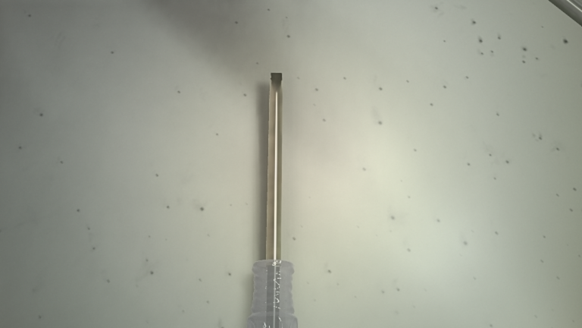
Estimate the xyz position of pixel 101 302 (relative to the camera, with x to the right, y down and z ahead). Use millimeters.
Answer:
(-60, 44, 163)

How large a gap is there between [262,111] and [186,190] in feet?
0.14

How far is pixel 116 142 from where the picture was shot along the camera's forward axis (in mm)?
185

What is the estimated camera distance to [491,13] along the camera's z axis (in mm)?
219

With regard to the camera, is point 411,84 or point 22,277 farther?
point 411,84

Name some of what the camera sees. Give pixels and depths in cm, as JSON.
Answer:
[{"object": "screwdriver", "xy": [272, 294], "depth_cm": 15.4}]

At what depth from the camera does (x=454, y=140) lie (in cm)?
19.4

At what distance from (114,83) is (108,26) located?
0.087 feet

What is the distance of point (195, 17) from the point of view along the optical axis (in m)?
0.21

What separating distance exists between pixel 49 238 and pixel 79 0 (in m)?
0.10

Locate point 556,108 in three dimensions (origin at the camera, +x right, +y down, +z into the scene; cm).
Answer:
(10.4, -2.1, 20.2)

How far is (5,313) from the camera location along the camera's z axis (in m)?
0.16

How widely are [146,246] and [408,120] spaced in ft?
0.35

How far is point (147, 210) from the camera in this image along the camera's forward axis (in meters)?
0.18

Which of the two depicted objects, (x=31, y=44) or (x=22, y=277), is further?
(x=31, y=44)

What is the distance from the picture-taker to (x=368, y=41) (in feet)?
0.69

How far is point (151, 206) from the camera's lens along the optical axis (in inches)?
6.96
